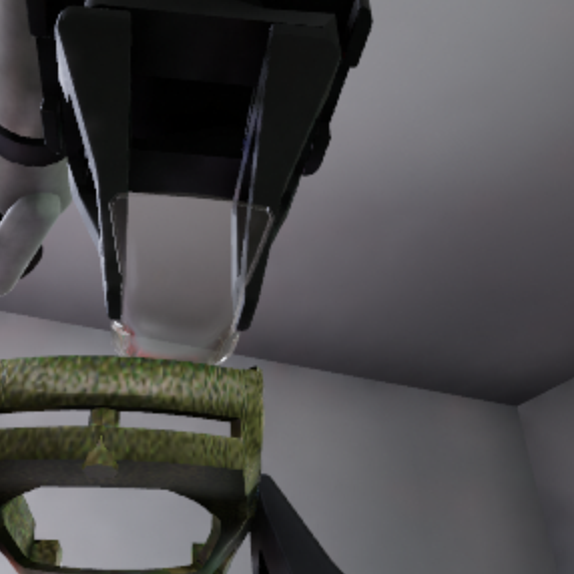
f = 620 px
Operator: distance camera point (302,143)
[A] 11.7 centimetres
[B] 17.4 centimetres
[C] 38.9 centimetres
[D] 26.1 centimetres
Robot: B
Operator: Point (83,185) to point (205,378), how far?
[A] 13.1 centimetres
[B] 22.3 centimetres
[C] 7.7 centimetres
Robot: A
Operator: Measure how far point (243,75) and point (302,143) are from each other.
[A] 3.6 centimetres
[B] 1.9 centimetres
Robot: A
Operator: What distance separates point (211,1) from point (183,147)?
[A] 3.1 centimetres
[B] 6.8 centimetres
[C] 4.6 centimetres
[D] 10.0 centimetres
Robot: C
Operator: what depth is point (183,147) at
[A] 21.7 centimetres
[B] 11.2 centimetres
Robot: A
